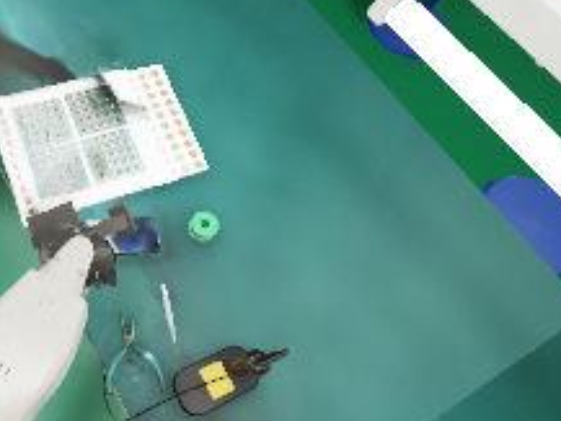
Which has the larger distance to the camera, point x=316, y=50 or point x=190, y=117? Point x=316, y=50 is the farther one.
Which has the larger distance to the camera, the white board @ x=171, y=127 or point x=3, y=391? The white board @ x=171, y=127 is the farther one.
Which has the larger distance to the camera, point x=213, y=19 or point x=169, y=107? Point x=213, y=19 is the farther one.
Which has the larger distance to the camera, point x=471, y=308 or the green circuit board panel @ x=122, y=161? Point x=471, y=308 is the farther one.
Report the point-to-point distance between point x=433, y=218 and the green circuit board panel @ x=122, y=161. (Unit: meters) Close to 0.681m.
